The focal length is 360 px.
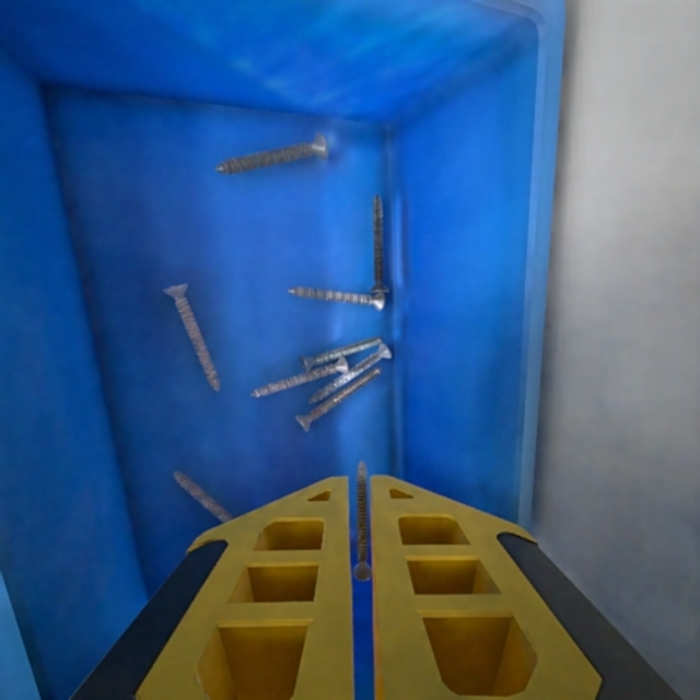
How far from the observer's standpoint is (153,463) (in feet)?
0.319

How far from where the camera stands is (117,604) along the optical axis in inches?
3.14

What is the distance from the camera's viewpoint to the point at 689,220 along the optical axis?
0.053 metres

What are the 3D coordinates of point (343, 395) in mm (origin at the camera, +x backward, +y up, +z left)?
(-113, -14, 2)

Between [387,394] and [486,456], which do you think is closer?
[486,456]

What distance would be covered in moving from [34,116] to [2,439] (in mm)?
65

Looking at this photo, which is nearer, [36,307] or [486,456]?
[36,307]

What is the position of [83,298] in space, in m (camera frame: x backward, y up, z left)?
(-0.084, 0.012, 0.062)

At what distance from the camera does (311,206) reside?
0.101m

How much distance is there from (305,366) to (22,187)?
0.069 m

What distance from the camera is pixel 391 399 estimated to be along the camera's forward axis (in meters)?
0.124

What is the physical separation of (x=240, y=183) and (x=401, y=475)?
0.106 metres

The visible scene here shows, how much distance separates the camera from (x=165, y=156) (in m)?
0.086

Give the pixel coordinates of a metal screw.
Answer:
(322,152)

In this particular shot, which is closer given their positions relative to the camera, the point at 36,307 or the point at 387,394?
the point at 36,307

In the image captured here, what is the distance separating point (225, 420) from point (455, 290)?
0.238 feet

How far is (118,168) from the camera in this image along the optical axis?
0.271 ft

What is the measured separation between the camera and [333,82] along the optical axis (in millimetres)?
80
